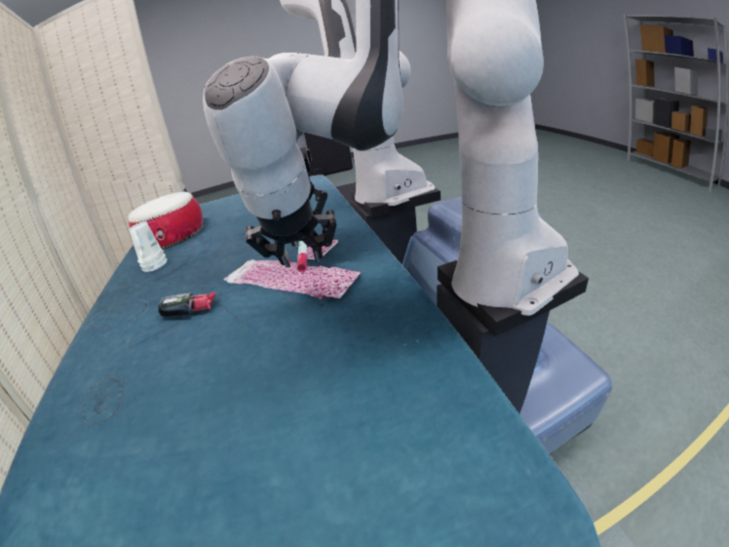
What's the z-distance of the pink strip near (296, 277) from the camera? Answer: About 0.672 m
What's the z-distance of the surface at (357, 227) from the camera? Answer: About 0.841 m
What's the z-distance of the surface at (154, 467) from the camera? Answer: About 0.325 m
